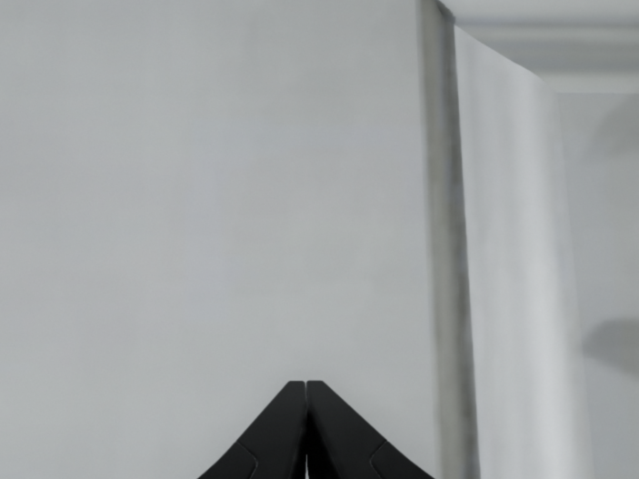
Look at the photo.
distance from fingertips to the point at (524, 284): 110 millimeters
the point at (486, 212) offset from gripper (L/R): Right 75 millimeters
fingertip-to-point at (572, 304) distance: 119 millimeters
